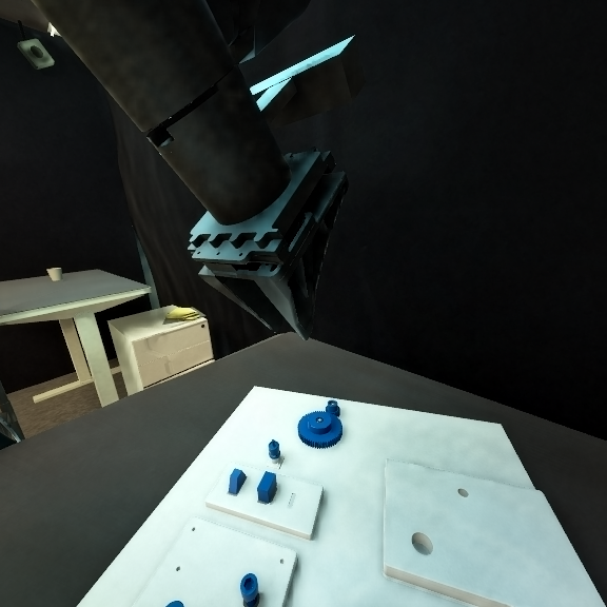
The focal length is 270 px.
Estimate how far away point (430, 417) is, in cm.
39.0
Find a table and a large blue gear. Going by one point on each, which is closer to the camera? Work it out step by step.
Table: at (87, 294), depth ≈ 128.7 cm
Large blue gear: at (308, 425), depth ≈ 36.7 cm
Comparison: 36.7 < 128.7
Closer: large blue gear
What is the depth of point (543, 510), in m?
0.249
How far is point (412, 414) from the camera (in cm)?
39.8
